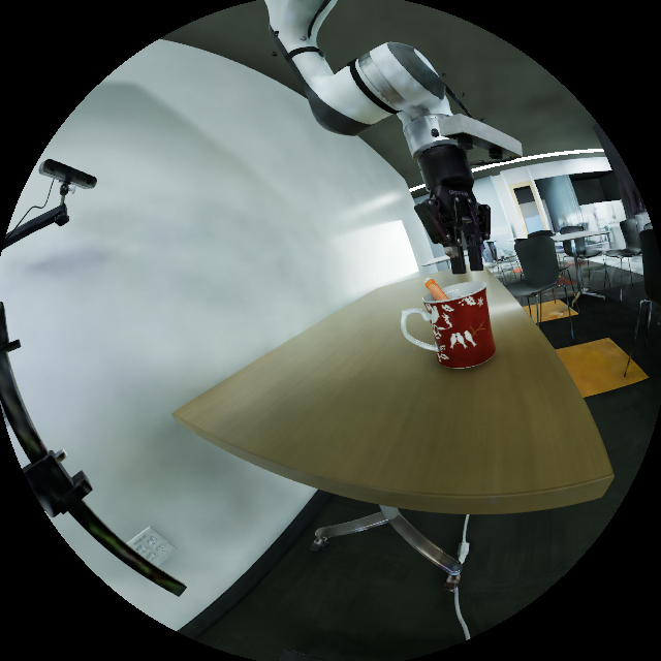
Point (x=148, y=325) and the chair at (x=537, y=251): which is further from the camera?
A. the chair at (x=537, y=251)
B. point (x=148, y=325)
A. the chair at (x=537, y=251)
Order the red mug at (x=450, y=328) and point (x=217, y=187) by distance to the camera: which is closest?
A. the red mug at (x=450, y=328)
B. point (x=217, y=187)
A. the red mug at (x=450, y=328)
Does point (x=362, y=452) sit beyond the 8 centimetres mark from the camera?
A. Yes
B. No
A. Yes
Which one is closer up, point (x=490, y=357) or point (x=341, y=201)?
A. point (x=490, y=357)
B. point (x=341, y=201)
A. point (x=490, y=357)
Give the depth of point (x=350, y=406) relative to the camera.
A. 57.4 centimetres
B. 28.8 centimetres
B. 28.8 centimetres
